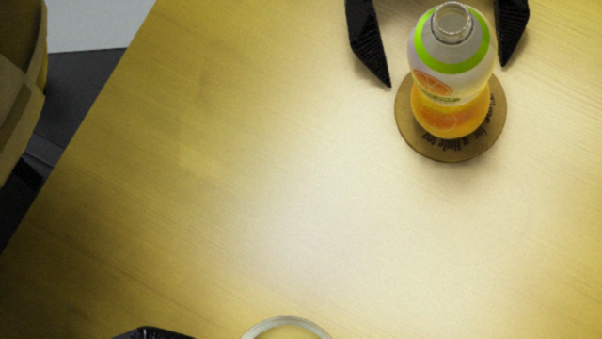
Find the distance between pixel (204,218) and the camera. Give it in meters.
1.15 m
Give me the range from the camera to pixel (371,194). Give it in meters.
1.14 m
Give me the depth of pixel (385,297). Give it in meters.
1.12 m
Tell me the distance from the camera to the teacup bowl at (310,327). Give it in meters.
1.06 m
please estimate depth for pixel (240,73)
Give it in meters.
1.18 m
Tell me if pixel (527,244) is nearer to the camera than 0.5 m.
no
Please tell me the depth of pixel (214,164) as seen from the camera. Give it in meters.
1.16 m
